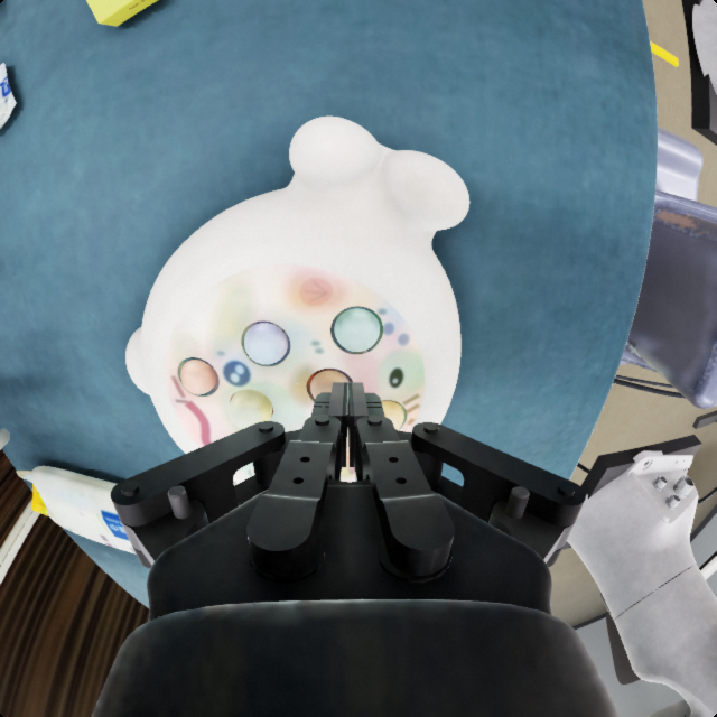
What's the depth of the point at (36,140) in this frame? Reply in plain English.

Relative to the camera, the point at (36,140) sits at a depth of 132 millimetres.

How much further from the camera does the point at (111,303) appear to be than the point at (539,42)? Reply in plain English.

The front-to-back separation from the point at (539,42) back to the point at (111,303) is 73 millimetres.

Quick one: depth of the point at (331,171)? Reply in plain English.

From the viewpoint of this photo, the point at (331,171) is 123 millimetres away.

What is the distance between the camera and the point at (533,36)? Reply in plain English.

In this image, the depth of the point at (533,36) is roughly 124 millimetres.

